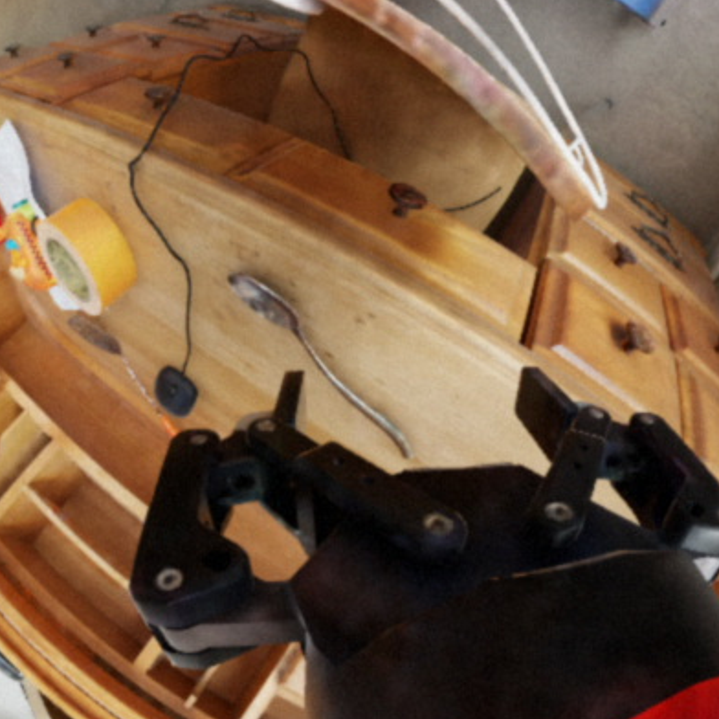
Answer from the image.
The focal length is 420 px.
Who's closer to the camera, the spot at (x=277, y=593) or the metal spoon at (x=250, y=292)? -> spot at (x=277, y=593)
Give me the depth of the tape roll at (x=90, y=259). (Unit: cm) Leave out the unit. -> 32.0
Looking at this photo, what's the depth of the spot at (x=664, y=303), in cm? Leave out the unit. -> 42.1
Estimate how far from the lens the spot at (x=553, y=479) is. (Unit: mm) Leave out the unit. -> 84
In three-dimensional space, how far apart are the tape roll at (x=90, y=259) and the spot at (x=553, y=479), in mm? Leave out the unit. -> 389
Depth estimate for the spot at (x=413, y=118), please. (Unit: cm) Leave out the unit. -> 49.8
